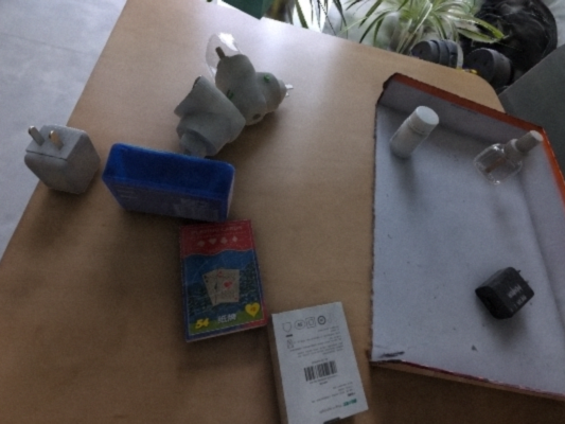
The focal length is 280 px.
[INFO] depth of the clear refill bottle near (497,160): 0.34 m.
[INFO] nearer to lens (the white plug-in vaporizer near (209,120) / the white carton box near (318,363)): The white carton box.
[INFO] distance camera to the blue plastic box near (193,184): 0.22 m.
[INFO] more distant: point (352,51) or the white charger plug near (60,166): Point (352,51).
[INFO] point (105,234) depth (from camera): 0.24 m.
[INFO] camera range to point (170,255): 0.25 m.
